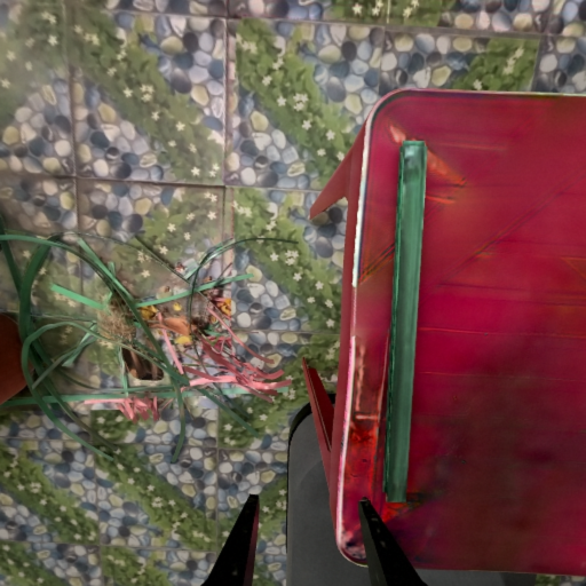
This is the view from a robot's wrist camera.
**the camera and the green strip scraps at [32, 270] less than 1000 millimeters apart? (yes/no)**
yes

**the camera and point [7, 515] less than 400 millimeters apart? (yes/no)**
no

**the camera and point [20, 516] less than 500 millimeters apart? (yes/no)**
no

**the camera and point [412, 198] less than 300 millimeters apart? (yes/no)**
yes

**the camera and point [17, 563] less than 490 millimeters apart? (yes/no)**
no

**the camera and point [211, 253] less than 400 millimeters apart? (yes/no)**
no

